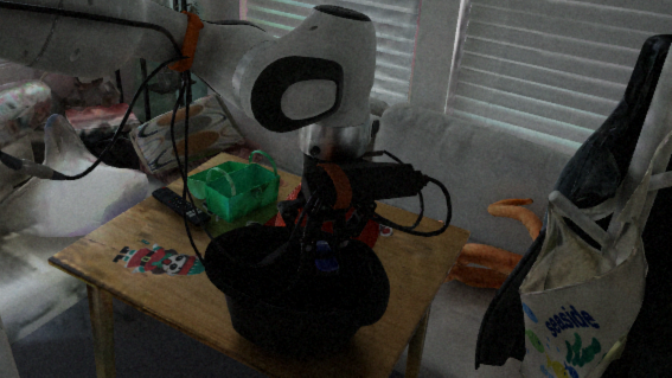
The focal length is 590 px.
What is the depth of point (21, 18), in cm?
44.8
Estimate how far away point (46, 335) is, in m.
1.55
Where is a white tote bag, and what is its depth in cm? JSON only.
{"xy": [565, 279], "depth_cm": 80.4}
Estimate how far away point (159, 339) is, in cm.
155.4
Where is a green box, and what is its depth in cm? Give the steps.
Pixel: (226, 190)
Opposite edges: (206, 200), (277, 172)
Span in the image = sqrt((277 - 206)^2 + (200 - 172)^2) = 76 px
Real span: about 15.2 cm
Depth = focal length * real span / span in the image = 590 * 15.2 / 76 = 118.0 cm
